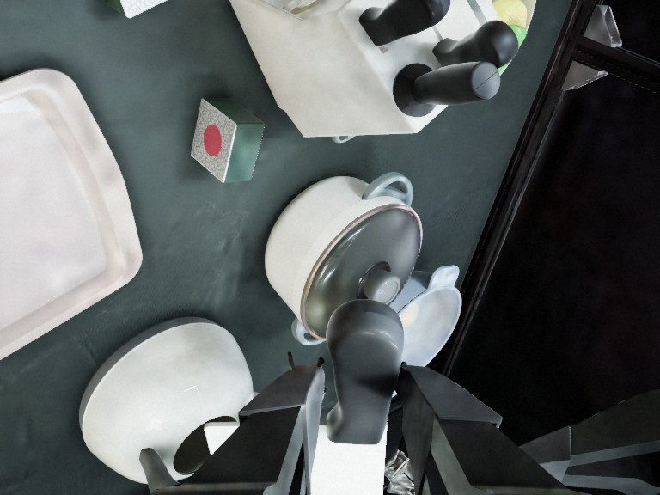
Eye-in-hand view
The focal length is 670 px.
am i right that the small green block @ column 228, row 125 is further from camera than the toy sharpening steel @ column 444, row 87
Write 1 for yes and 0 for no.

1

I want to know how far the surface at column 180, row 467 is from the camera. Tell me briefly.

Around 0.507 m.

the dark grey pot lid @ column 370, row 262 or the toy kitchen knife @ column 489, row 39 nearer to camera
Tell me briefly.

I'd say the toy kitchen knife.

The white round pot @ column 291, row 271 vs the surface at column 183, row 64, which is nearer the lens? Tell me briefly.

I'd say the surface at column 183, row 64.

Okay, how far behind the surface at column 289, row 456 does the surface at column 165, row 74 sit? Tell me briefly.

Estimated 0.238 m.

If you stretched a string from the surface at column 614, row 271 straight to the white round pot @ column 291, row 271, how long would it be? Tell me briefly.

Somewhere around 0.356 m.

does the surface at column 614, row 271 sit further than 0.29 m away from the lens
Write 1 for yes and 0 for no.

1

